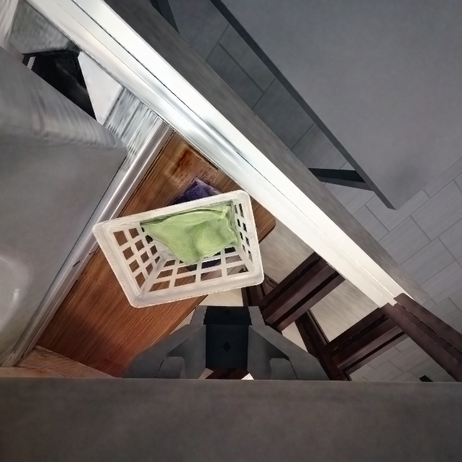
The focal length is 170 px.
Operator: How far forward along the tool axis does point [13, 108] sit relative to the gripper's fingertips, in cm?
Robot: Approximately 0.7 cm
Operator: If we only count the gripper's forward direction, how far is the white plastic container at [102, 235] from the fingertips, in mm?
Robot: Approximately 86 mm
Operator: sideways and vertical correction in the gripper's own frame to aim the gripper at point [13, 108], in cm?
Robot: 10.2 cm left, then 10.1 cm up
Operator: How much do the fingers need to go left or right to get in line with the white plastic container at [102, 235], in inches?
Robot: 4.7 in left
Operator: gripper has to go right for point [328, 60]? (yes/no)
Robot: Yes
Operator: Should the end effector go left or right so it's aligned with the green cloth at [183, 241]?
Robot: Left
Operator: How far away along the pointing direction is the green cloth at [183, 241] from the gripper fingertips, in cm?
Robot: Approximately 13.8 cm
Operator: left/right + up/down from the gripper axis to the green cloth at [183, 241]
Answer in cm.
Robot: 5.6 cm left, then 1.9 cm up
